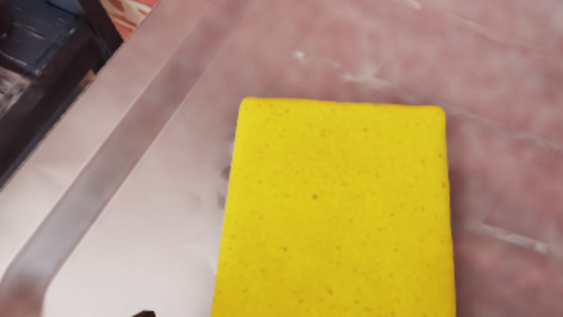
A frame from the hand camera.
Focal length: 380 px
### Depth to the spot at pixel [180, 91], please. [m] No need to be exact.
approximately 0.16 metres

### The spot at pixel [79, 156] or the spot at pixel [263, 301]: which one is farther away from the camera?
the spot at pixel [79, 156]

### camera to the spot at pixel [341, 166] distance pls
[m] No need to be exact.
approximately 0.12 metres

